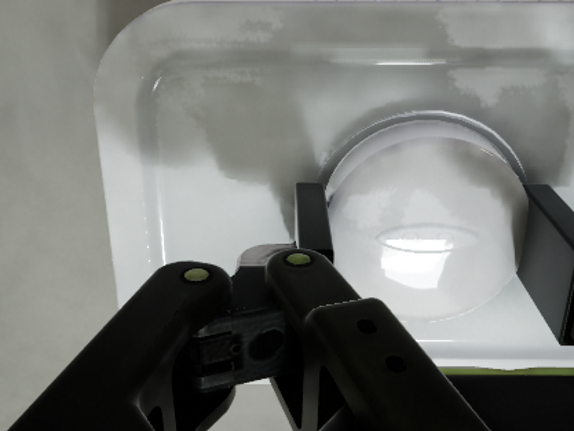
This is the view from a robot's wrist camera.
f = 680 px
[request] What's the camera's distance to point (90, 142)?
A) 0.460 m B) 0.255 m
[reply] B
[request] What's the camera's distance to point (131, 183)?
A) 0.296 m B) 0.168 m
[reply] B
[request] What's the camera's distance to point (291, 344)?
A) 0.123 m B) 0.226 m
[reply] A
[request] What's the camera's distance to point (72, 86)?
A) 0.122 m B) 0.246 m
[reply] B
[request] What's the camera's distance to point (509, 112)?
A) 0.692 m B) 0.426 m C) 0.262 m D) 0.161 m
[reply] D
